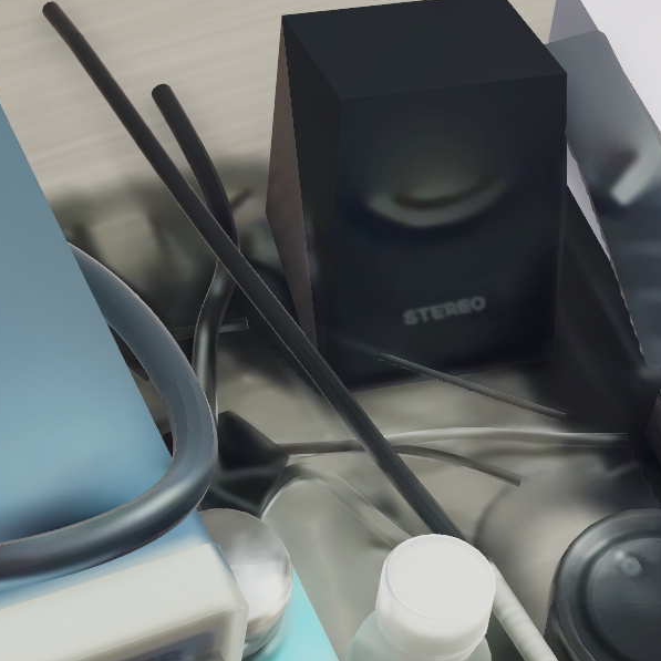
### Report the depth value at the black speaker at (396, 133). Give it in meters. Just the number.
0.637

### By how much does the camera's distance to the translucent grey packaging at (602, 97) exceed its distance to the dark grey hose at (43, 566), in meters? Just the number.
0.271

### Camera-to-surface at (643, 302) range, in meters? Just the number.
0.663

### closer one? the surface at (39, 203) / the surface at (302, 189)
surface at (39, 203)

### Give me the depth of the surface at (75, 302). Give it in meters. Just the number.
0.435

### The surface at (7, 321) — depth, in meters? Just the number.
0.430

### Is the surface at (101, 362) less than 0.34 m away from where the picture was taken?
No.

